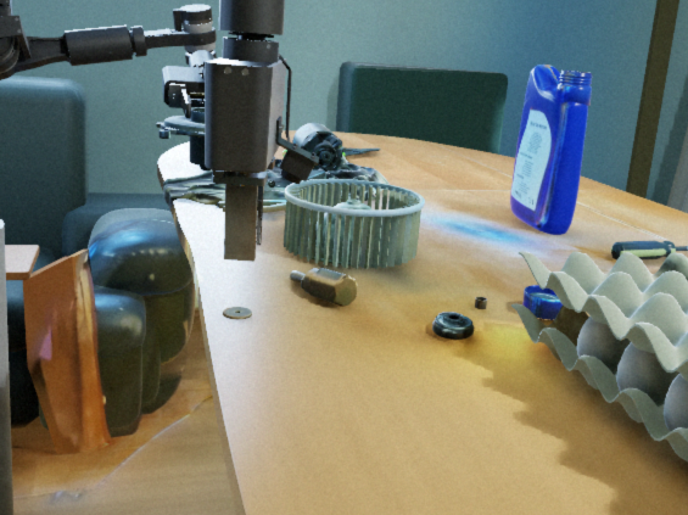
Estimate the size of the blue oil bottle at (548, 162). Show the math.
True size ≈ 20.0 cm
Endpoints: (539, 230), (560, 73)
Size in pixels = √((560 − 539)² + (230 − 73)²) = 158 px
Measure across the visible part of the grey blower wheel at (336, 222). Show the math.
True size ≈ 14.1 cm
Endpoints: (285, 217), (418, 230)
Size in pixels = √((418 − 285)² + (230 − 217)²) = 134 px
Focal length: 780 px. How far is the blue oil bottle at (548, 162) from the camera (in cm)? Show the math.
Depth = focal length × true size ÷ size in pixels = 780 × 20.0 ÷ 158 = 98.7 cm
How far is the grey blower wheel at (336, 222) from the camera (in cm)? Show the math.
Depth = focal length × true size ÷ size in pixels = 780 × 14.1 ÷ 134 = 82.1 cm
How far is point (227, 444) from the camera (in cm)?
45.5
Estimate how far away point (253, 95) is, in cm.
52.5
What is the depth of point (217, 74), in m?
0.520
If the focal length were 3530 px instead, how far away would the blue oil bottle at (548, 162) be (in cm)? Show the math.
Depth = focal length × true size ÷ size in pixels = 3530 × 20.0 ÷ 158 = 446.8 cm
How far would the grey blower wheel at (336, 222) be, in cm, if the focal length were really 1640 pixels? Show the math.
Depth = focal length × true size ÷ size in pixels = 1640 × 14.1 ÷ 134 = 172.6 cm
